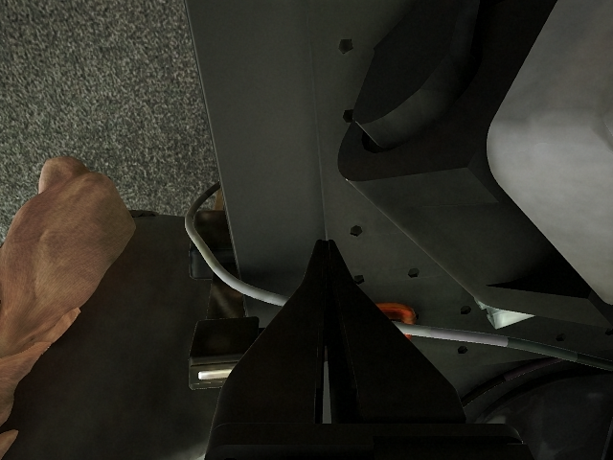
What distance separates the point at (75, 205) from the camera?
418 millimeters
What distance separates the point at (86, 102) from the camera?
960 millimeters
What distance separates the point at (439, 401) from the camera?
102 millimeters
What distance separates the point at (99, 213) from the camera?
429 millimeters
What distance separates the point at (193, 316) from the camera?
431 millimeters
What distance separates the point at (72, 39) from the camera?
904 millimeters
